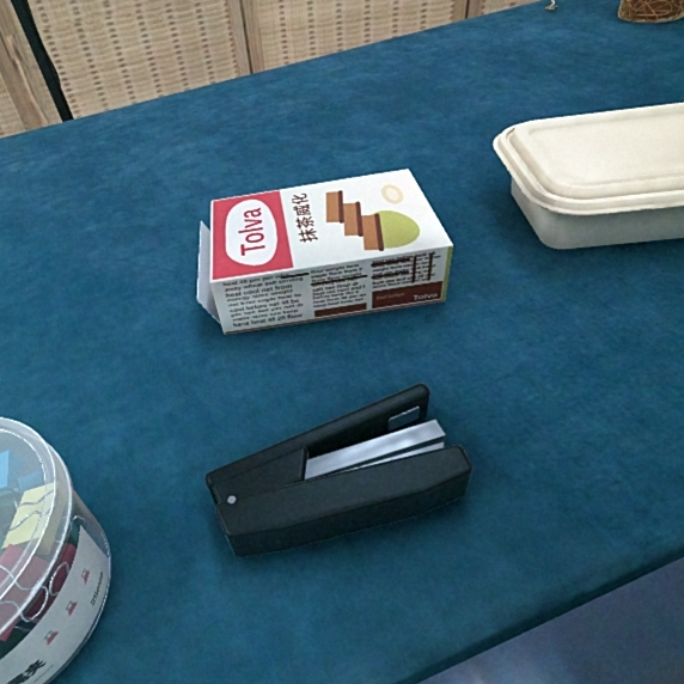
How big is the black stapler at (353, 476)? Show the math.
Physical size ≈ 11.2 cm
Endpoints: (223, 531), (445, 438)
Size in the image = √((445 − 223)² + (531 − 438)²) = 241 px
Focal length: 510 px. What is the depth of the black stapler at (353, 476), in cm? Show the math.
Distance from the camera = focal length × physical size / size in the image = 510 × 11.2 / 241 = 23.7 cm
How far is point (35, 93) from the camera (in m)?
1.131
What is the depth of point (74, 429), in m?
0.302
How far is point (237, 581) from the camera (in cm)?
22.8
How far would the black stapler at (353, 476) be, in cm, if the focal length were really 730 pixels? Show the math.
Distance from the camera = focal length × physical size / size in the image = 730 × 11.2 / 241 = 33.9 cm
